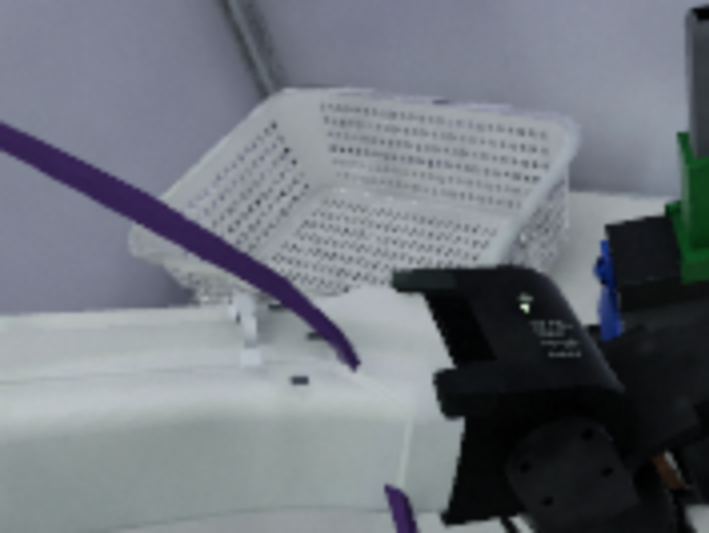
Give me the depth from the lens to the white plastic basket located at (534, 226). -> Close to 30.0 in.
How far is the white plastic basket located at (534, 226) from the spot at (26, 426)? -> Roughly 22.5 in in a straight line.
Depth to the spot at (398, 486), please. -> Roughly 10.8 in from the viewpoint.
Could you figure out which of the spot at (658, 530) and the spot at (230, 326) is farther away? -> I think the spot at (658, 530).
